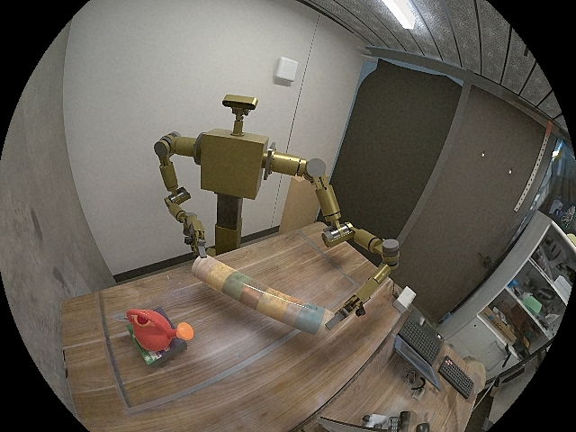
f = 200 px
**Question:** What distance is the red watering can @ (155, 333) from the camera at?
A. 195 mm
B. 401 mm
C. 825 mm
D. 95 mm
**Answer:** B. 401 mm

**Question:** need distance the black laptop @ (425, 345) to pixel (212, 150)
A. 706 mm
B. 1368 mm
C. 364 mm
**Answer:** B. 1368 mm

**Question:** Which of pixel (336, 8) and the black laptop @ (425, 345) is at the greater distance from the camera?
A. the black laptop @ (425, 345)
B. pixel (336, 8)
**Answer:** B. pixel (336, 8)

